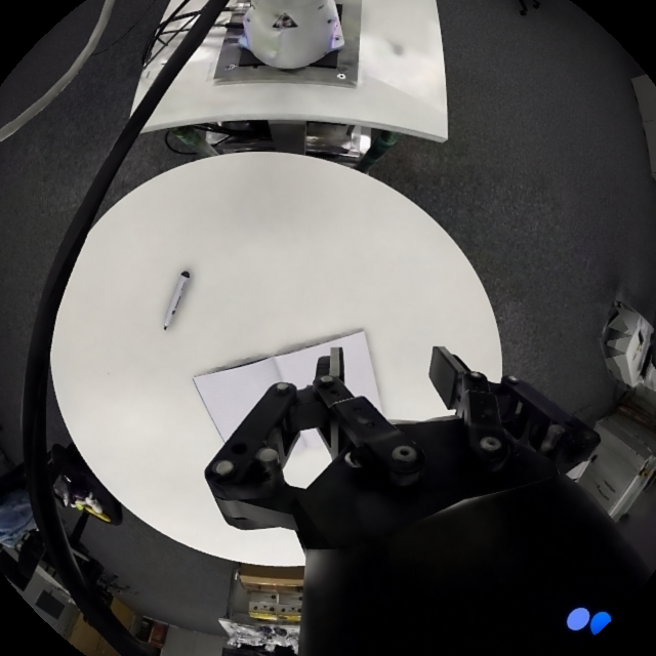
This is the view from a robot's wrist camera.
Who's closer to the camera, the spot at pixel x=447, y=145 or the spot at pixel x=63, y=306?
spot at pixel x=63, y=306
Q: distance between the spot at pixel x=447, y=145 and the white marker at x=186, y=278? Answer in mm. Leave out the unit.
1303
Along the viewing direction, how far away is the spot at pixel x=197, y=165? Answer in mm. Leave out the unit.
408
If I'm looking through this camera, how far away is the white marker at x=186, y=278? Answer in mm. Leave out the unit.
448
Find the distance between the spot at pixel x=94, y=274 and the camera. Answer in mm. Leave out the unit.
437
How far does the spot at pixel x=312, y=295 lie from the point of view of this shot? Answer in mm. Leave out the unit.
492
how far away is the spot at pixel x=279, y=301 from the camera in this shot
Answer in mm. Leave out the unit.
490
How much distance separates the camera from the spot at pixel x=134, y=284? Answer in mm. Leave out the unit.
455
